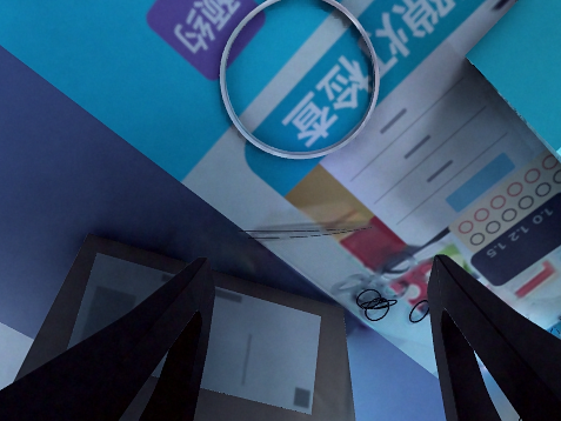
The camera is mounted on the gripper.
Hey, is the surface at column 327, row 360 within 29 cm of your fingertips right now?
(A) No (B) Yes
(B) Yes
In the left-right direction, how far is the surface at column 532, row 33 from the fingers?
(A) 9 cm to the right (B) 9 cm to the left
(A) 9 cm to the right
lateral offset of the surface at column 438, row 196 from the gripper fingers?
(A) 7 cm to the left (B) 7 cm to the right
(B) 7 cm to the right
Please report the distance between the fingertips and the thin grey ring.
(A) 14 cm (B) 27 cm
(A) 14 cm
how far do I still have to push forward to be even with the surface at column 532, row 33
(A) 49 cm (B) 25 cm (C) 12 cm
(C) 12 cm
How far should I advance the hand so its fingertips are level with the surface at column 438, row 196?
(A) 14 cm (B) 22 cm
(A) 14 cm
